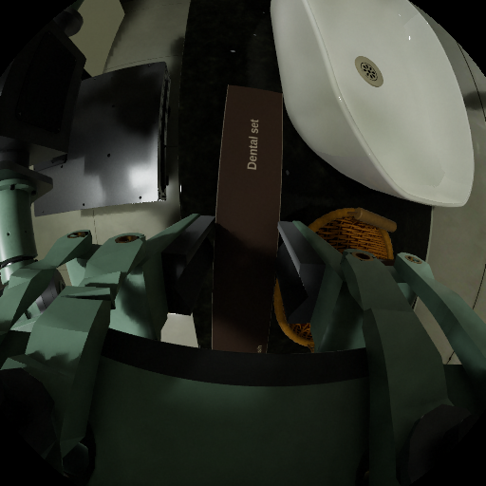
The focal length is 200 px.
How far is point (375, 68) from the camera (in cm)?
20.0
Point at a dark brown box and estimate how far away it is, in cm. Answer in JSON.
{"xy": [242, 238], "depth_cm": 9.5}
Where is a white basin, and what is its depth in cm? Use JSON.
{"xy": [353, 113], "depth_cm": 20.8}
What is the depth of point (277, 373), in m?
0.020
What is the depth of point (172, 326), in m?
1.083
